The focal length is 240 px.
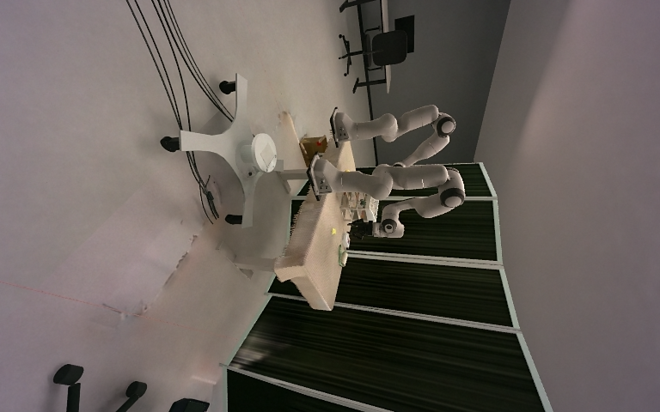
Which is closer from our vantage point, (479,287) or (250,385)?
(250,385)

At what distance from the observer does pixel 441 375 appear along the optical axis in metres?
1.390

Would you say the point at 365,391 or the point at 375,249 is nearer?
the point at 365,391

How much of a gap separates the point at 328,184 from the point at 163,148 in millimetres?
870

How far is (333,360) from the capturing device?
5.092ft

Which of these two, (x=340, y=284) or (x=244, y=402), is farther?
(x=340, y=284)

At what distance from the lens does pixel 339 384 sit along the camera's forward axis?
1.428m

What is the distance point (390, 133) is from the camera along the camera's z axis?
1502 mm

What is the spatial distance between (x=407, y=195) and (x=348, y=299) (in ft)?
3.503

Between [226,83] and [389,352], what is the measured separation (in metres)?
2.016

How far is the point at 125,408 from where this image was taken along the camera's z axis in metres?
1.017

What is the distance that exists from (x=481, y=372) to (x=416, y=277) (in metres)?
0.699

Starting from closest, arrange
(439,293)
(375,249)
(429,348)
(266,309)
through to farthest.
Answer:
(429,348), (439,293), (266,309), (375,249)

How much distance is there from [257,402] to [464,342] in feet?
4.452

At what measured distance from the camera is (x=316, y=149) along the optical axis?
108.15 inches

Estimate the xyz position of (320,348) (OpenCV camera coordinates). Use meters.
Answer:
(-0.060, 0.956, 1.629)

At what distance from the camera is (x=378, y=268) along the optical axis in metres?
2.073

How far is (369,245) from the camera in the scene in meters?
2.218

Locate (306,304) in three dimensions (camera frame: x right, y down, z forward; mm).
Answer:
(-191, 796, 1971)

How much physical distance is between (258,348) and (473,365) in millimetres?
1361

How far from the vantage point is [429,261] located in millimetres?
2004

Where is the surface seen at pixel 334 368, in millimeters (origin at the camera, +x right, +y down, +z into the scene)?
(29, 1007, 1507)

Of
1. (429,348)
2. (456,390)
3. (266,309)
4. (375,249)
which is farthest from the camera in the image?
(375,249)
